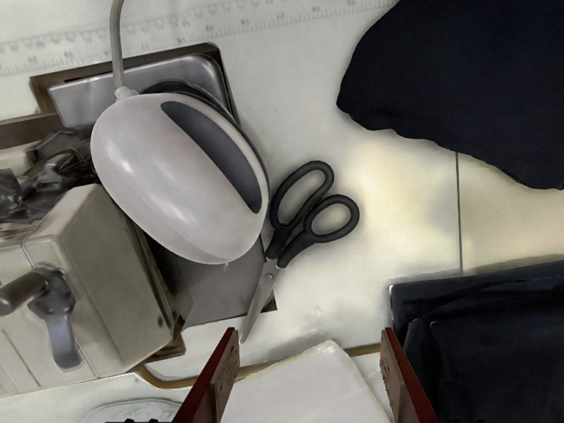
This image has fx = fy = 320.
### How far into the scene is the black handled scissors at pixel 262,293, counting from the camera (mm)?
292 mm

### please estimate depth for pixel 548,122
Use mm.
216 mm

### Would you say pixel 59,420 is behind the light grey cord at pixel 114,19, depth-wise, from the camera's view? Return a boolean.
true

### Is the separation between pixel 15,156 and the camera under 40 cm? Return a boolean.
true

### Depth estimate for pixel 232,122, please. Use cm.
21.8 cm

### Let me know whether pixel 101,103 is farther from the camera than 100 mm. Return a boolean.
true

